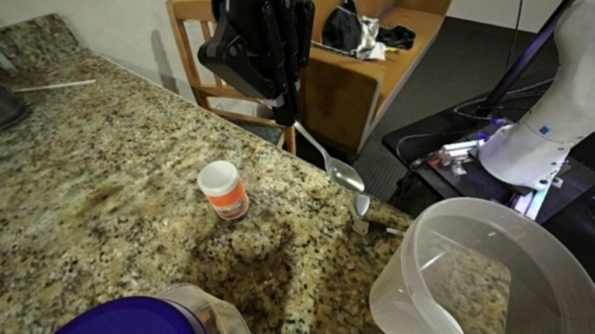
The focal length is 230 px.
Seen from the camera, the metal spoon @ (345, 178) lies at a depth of 26.7 centimetres.
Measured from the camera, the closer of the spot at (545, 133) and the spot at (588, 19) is the spot at (588, 19).
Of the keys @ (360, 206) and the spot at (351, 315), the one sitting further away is the keys @ (360, 206).
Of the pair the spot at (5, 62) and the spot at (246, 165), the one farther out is the spot at (5, 62).
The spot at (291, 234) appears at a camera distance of 34.6 centimetres.
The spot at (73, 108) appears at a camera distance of 54.3 centimetres.
